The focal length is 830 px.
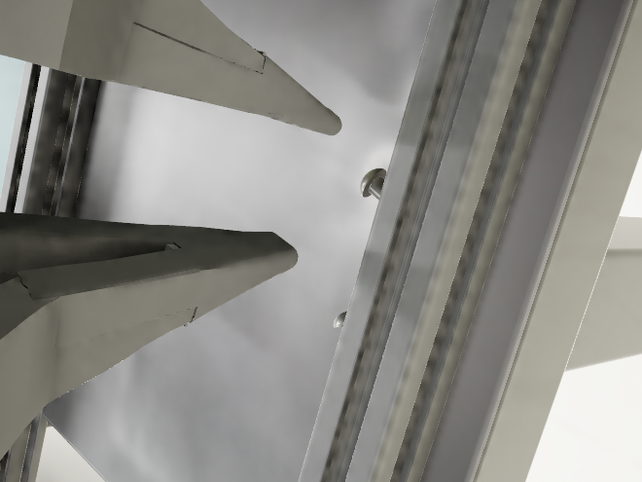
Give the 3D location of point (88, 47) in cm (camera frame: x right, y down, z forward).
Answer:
(-3.3, -2.7, 11.6)

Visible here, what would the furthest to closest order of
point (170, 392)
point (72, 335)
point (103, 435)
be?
point (103, 435)
point (170, 392)
point (72, 335)

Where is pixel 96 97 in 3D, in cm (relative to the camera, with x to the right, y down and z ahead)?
(-7.9, -5.0, 28.9)

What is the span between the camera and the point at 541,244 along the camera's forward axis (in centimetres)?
17.4

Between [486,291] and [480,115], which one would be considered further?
[486,291]

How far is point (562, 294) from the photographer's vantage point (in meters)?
0.18

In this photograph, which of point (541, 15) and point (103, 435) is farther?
point (103, 435)

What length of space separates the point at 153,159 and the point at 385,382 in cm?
13.1

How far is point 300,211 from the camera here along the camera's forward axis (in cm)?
22.4

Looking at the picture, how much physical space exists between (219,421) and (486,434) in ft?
0.30

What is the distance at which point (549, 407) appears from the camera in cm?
20.1

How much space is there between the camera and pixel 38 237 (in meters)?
0.16

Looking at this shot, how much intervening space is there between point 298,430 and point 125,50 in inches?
5.01

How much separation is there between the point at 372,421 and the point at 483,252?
43mm

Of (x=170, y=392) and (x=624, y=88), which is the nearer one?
(x=624, y=88)

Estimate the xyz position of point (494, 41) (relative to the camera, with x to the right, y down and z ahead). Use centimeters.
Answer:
(3.3, -3.8, 15.7)

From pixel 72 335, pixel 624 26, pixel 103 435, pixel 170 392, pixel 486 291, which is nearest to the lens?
pixel 72 335

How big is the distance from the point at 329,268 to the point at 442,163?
6.0 centimetres

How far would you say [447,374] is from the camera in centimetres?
18.3

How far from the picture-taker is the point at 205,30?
13.8cm

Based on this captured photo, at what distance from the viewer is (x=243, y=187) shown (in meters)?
0.24

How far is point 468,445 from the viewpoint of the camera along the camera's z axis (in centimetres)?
18.7

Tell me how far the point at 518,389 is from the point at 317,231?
6.6 cm
